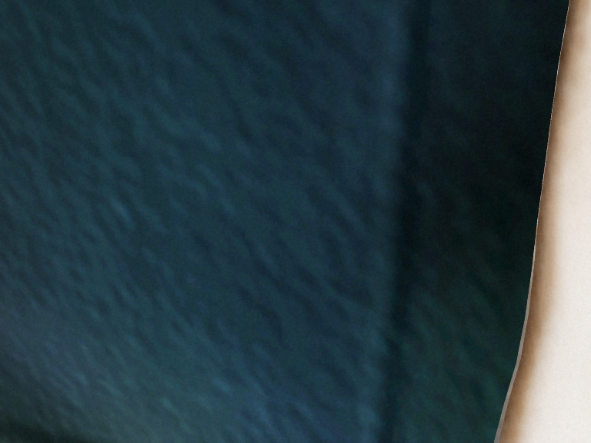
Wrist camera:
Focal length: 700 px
farther item, point (515, 218) vs point (1, 372) = point (1, 372)
point (25, 423) camera distance = 0.150 meters
point (25, 423) / point (1, 372) distance = 0.012 meters
range point (256, 48) to point (477, 331) = 0.051 meters
camera depth of point (328, 50) = 0.097 meters
point (256, 48) range from camera = 0.101 meters
